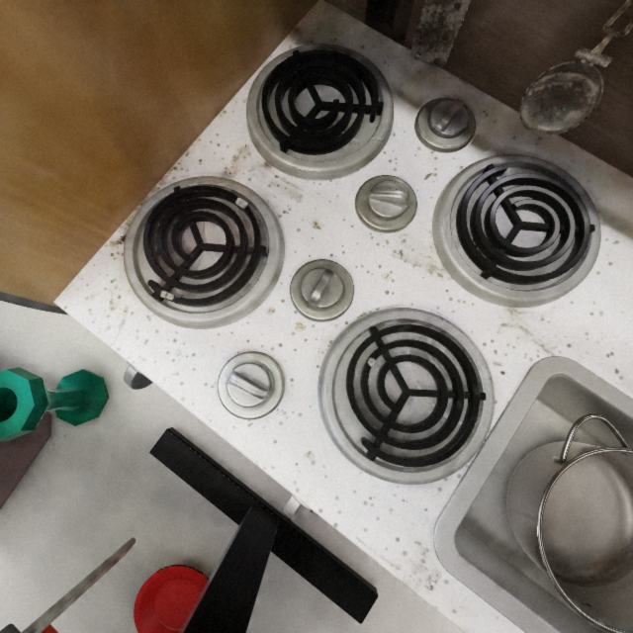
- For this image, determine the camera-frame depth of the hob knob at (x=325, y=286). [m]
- 0.256 m
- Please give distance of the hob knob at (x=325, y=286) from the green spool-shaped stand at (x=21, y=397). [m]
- 0.691 m
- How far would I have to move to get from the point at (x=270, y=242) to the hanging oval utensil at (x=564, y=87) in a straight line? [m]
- 0.225 m
